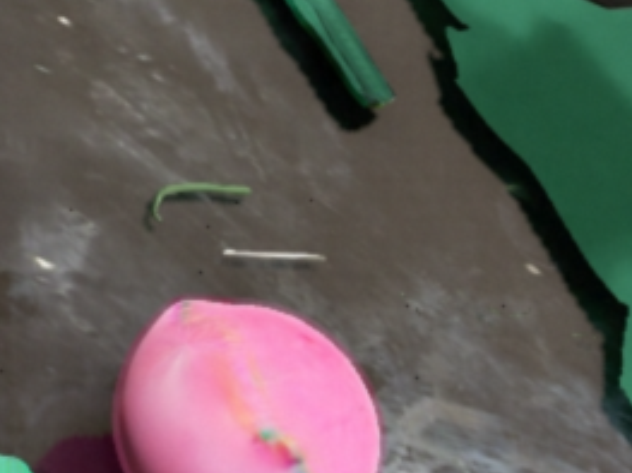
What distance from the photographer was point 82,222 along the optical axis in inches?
46.57

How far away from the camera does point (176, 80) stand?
122.9cm

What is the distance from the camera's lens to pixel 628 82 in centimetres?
130.2

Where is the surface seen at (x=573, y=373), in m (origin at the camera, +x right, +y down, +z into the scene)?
(0.044, 0.023, 1.239)

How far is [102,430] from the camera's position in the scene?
45.10 inches

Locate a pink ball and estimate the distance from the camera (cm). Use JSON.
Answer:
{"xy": [191, 426], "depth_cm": 111.8}

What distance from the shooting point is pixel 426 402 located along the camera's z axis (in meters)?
1.206

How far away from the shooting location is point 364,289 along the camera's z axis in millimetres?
1219

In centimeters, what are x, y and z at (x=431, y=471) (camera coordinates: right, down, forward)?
(1.9, 3.9, 119.2)

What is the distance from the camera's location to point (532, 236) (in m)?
1.262

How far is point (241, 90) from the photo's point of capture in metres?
1.239
